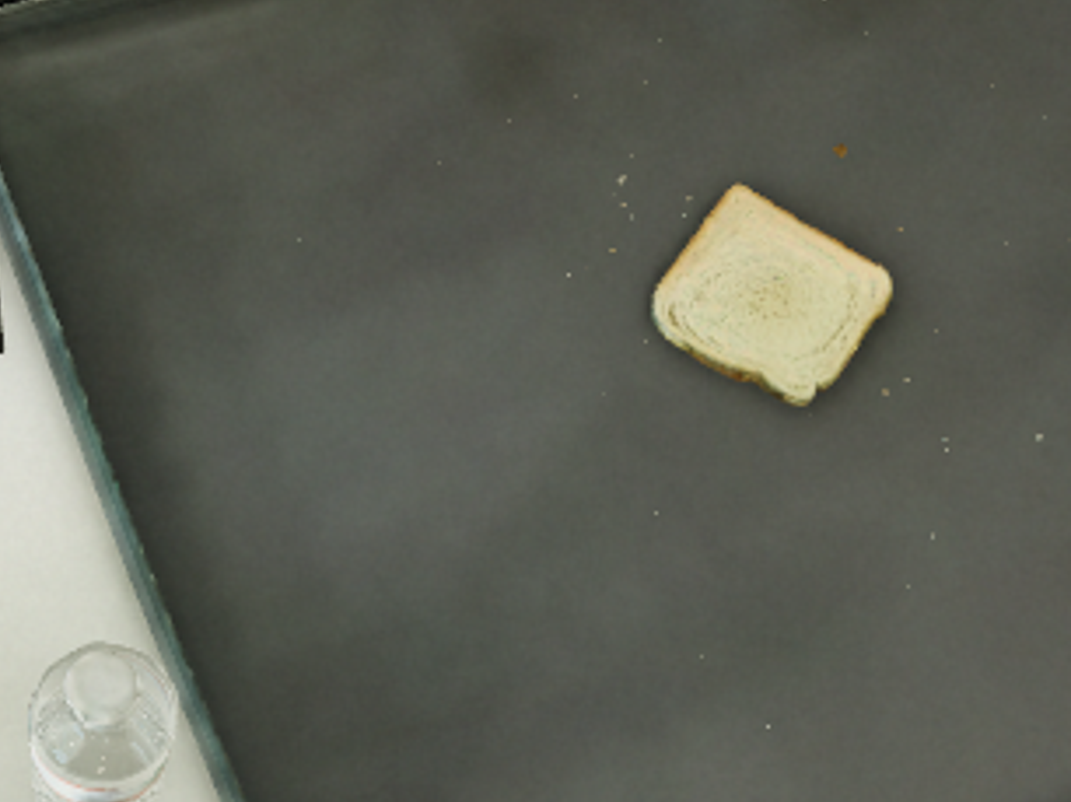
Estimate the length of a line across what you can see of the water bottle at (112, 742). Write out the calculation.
True size: about 6.0 cm
Endpoints: (32, 742), (171, 742)
Size in the image = 171 - 32 = 139 px
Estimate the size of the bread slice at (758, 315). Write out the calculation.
True size: about 9.8 cm
Endpoints: (686, 276), (846, 362)
Size in the image = sqrt((846 - 686)^2 + (362 - 276)^2) = 182 px
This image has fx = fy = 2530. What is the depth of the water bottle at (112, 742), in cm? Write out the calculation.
Depth = focal length * true size / size in the image = 2530 * 6.0 / 139 = 109.2 cm
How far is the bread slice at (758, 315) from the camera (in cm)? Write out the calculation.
Depth = focal length * true size / size in the image = 2530 * 9.8 / 182 = 136.2 cm
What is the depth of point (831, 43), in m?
1.433
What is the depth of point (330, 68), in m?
1.384
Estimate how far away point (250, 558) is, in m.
1.293
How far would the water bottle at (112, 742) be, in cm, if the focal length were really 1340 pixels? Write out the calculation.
Depth = focal length * true size / size in the image = 1340 * 6.0 / 139 = 57.8 cm
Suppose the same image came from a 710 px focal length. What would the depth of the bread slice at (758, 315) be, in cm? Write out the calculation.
Depth = focal length * true size / size in the image = 710 * 9.8 / 182 = 38.2 cm
